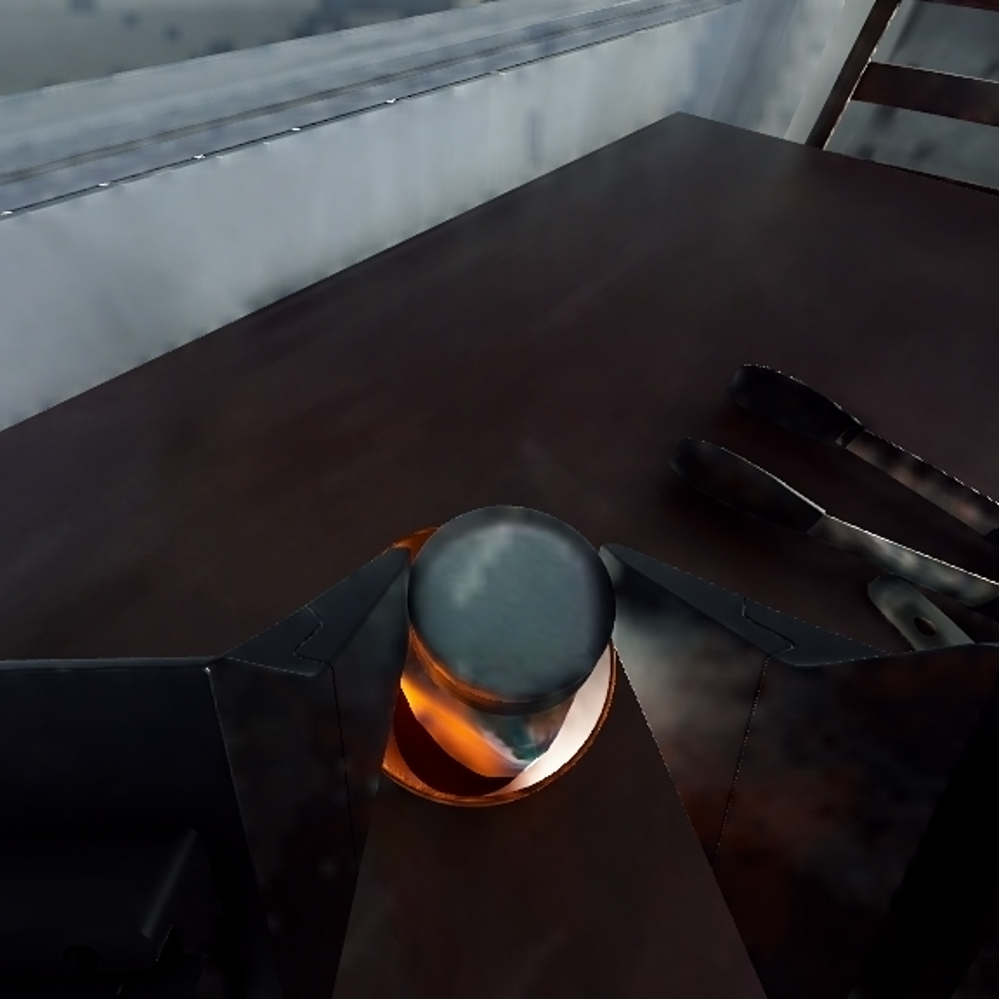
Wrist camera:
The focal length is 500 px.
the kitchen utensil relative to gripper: Right 0.20 metres, down 0.08 metres and forward 0.08 metres.
